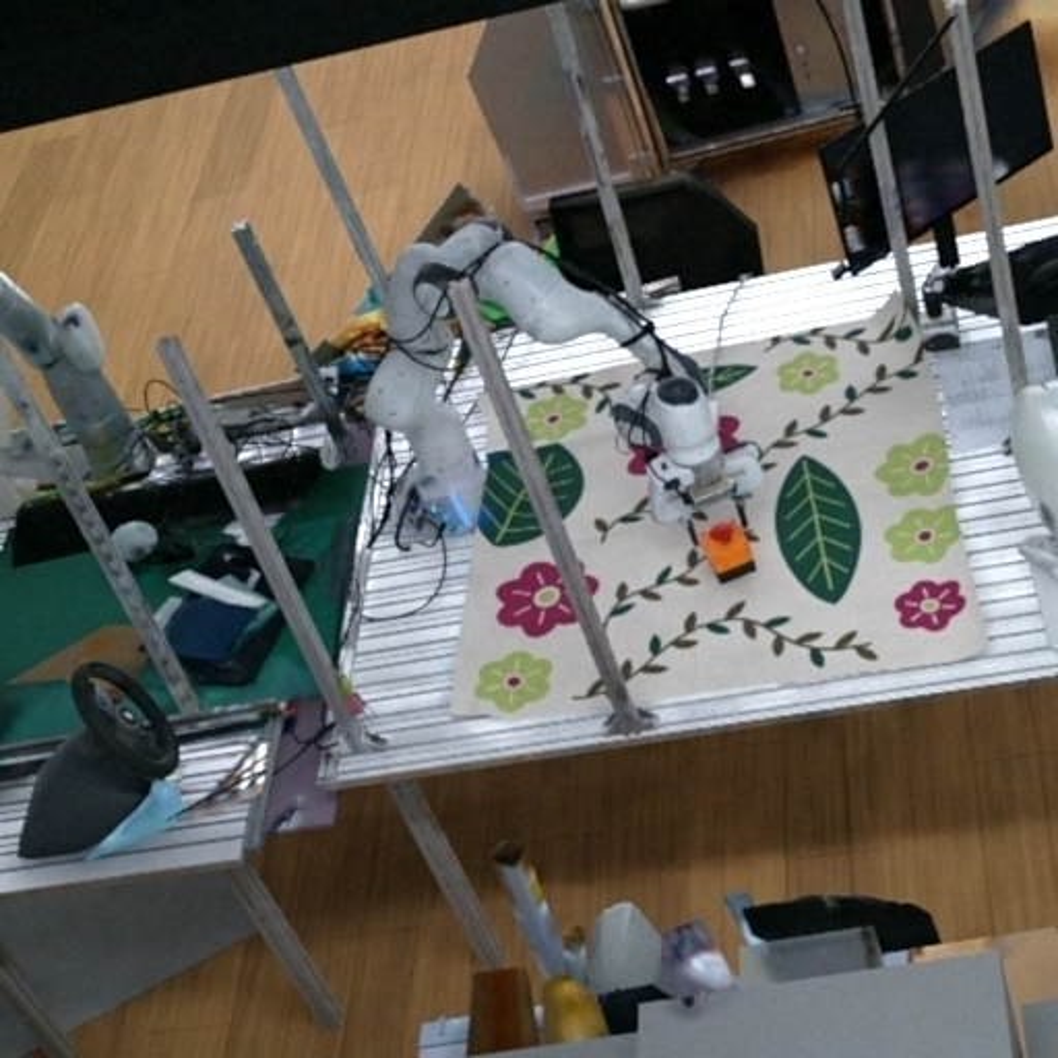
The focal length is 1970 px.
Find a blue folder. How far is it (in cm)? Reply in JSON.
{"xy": [207, 631], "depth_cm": 381.7}
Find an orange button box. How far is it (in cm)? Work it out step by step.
Location: (722, 556)
Edge pixels: (717, 524), (738, 578)
Size in pixels = sqrt((738 - 717)^2 + (578 - 524)^2) = 58 px
Physical size: about 10.4 cm
Distance = focal length * physical size / size in pixels = 1970 * 10.4 / 58 = 353.2 cm
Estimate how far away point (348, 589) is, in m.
3.849
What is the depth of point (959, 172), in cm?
375.3
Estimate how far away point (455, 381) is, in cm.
411.2
